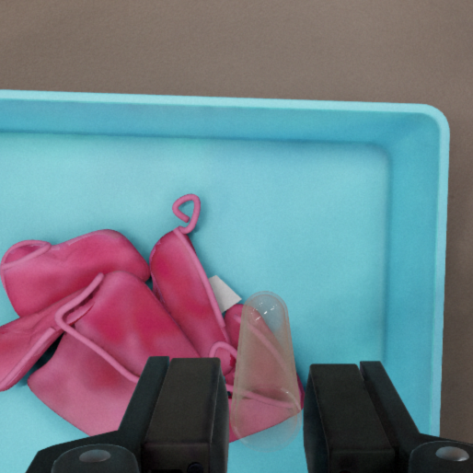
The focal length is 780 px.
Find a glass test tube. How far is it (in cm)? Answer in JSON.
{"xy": [268, 416], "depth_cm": 18.2}
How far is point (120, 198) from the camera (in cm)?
45.5
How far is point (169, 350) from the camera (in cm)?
42.4
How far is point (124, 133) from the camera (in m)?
0.45
